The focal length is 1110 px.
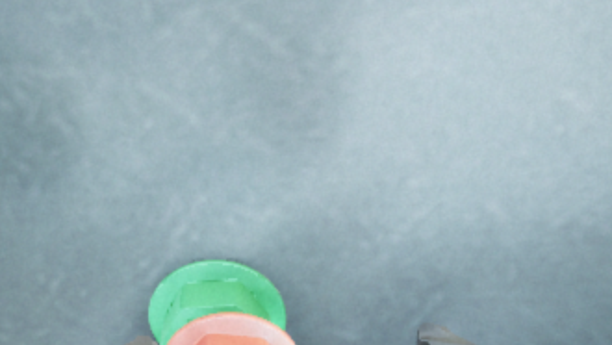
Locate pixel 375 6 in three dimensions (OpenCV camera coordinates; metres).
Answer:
(0.015, -0.035, 0.236)

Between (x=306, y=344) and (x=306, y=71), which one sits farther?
(x=306, y=344)

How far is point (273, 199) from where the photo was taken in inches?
10.24

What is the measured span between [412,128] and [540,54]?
0.106ft

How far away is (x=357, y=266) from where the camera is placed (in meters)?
0.270

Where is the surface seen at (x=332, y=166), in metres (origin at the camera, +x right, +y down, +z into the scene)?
(0.006, -0.001, 0.256)

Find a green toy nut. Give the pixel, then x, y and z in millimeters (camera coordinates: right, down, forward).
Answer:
(177, 305), at (-31, 32, 265)

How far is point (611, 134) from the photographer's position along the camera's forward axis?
0.827 feet

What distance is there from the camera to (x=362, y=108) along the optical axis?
24.8 centimetres

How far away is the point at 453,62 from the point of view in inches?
9.56

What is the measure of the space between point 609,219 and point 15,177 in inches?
5.52

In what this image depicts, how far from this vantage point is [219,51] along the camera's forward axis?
0.241 metres

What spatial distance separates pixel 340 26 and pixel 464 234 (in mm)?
61

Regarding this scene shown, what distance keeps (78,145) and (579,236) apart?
120 millimetres

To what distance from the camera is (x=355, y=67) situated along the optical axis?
9.58 inches

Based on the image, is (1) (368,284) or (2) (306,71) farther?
(1) (368,284)

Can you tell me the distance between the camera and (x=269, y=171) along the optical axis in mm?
256
